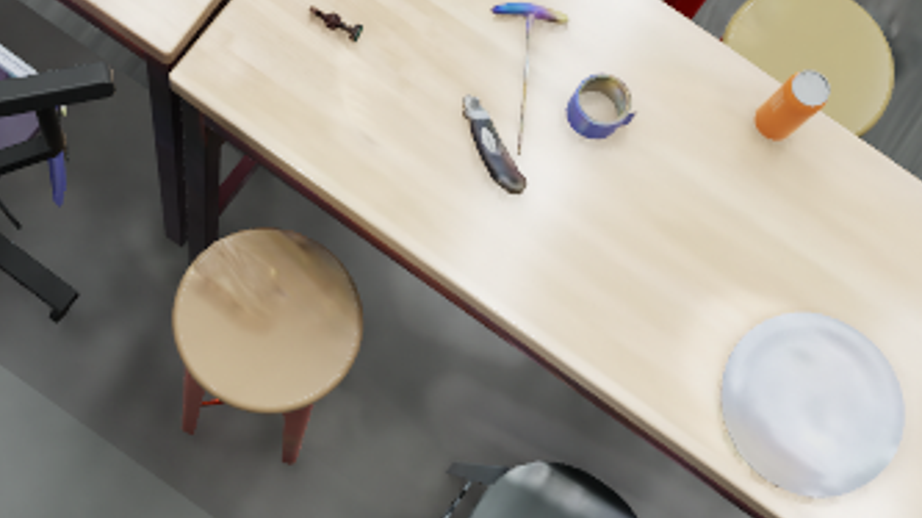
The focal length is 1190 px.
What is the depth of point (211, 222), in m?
2.47
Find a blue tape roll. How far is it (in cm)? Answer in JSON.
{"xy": [577, 123], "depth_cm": 183.7}
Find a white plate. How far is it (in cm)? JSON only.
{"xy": [812, 397], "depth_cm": 180.1}
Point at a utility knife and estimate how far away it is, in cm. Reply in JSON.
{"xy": [499, 164], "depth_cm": 181.2}
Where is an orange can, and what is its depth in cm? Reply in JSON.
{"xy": [796, 109], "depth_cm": 177.4}
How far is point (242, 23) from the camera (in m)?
1.86
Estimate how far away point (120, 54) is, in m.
2.89
